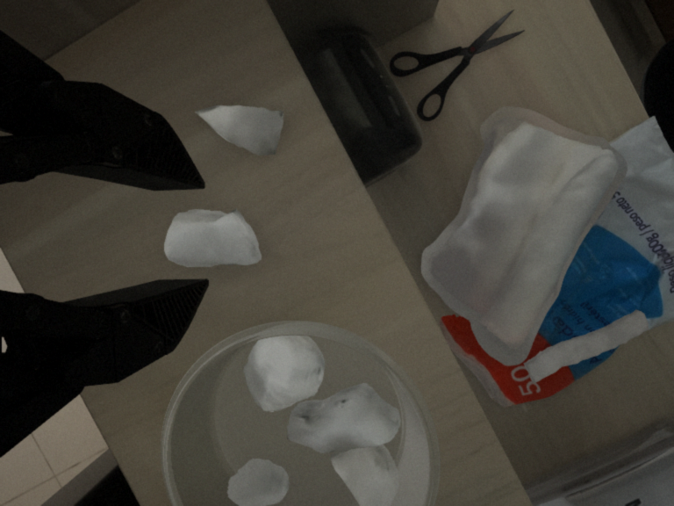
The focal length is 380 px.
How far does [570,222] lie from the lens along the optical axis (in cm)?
41.9

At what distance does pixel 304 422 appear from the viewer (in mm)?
224

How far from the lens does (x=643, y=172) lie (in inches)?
18.14

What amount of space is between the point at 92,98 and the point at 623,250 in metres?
0.553

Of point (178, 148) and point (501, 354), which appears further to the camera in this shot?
point (501, 354)

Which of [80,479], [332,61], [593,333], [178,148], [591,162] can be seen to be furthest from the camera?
[80,479]

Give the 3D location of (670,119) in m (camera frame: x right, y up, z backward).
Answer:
(0.516, 0.207, -0.588)

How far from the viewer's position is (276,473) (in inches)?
9.39

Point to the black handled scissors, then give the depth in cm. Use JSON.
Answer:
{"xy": [444, 86], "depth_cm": 47.9}

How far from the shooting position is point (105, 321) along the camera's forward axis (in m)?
0.117

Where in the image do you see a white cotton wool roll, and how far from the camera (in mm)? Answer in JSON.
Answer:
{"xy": [510, 261], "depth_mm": 446}

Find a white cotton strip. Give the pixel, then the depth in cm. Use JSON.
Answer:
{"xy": [537, 370], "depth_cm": 46.1}

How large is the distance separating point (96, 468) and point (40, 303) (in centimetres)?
79.5

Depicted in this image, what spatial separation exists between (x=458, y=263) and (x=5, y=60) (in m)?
0.438

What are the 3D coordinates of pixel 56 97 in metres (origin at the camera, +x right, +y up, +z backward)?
(-0.073, 0.041, -0.099)

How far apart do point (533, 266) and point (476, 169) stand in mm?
131

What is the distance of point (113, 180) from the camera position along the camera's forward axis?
0.155 meters

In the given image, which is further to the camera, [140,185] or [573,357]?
[573,357]

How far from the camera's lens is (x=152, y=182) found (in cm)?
16.2

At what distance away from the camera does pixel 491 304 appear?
0.453 meters
